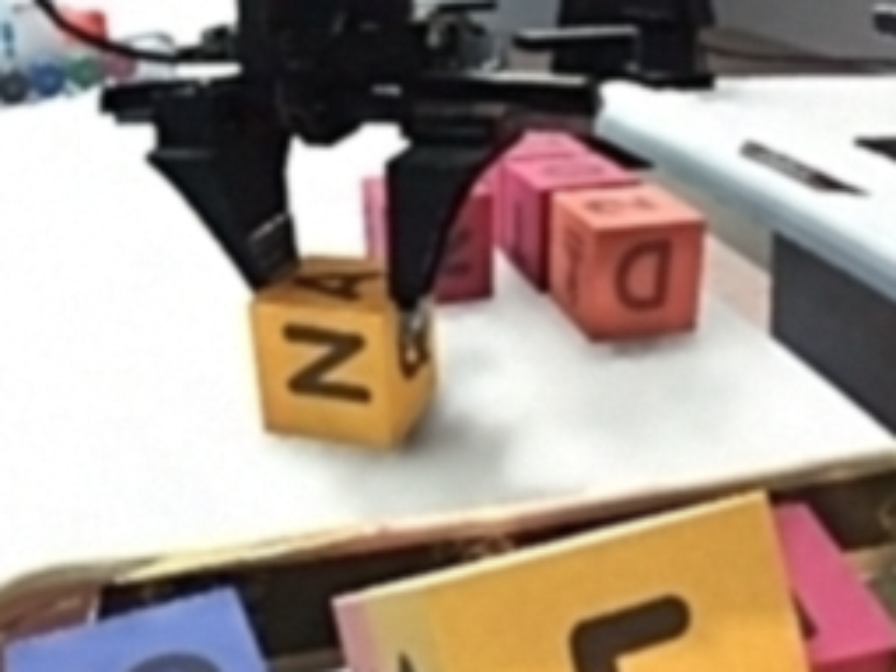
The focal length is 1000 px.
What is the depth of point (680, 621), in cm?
12.4
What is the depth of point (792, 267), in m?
0.845
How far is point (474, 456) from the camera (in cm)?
33.1
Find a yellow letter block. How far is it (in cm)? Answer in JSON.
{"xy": [358, 393], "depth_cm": 32.4}
